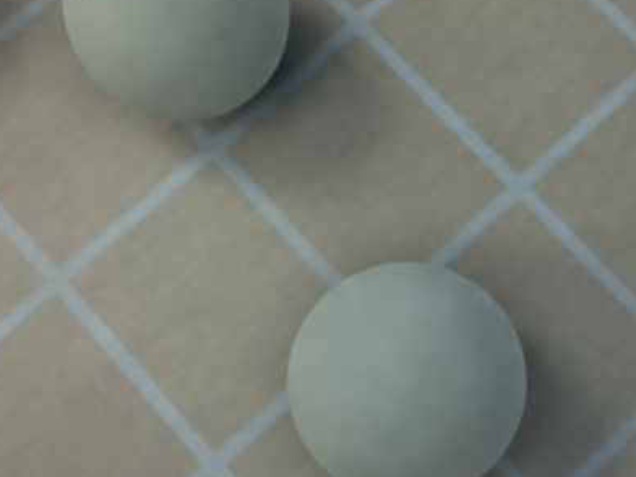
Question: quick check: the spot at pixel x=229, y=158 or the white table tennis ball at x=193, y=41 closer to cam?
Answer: white table tennis ball at x=193, y=41

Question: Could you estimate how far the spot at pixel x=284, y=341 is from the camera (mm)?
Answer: 179

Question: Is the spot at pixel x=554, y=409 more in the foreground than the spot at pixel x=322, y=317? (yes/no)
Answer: No

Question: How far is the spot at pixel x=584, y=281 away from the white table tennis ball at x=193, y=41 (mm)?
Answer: 85

